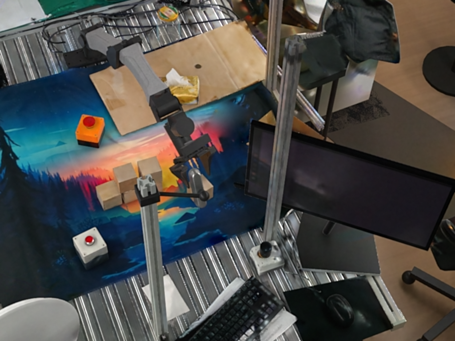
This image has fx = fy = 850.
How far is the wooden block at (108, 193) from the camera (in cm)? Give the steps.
True size ≈ 7.8 cm
Edge pixels: (104, 183), (113, 206)
Size in the image = √((113 − 104)² + (206 − 183)²) = 25 px
Depth = focal length × true size / size in the image = 850 × 7.8 / 25 = 265.2 cm
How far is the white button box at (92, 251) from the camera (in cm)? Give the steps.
True size ≈ 10.7 cm
Edge pixels: (83, 232), (99, 264)
Size in the image = √((99 − 83)² + (264 − 232)²) = 36 px
Depth = focal length × true size / size in the image = 850 × 10.7 / 36 = 252.6 cm
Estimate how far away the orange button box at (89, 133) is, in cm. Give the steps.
True size ≈ 10.3 cm
Edge pixels: (87, 146), (93, 116)
Size in the image = √((93 − 87)² + (146 − 116)²) = 31 px
Depth = focal length × true size / size in the image = 850 × 10.3 / 31 = 282.4 cm
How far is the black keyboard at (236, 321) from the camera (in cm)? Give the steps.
True size ≈ 12.9 cm
Edge pixels: (220, 306), (254, 339)
Size in the image = √((254 − 220)² + (339 − 306)²) = 47 px
Depth = focal length × true size / size in the image = 850 × 12.9 / 47 = 233.3 cm
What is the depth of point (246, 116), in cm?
282.2
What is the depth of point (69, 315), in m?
2.094
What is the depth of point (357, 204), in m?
2.298
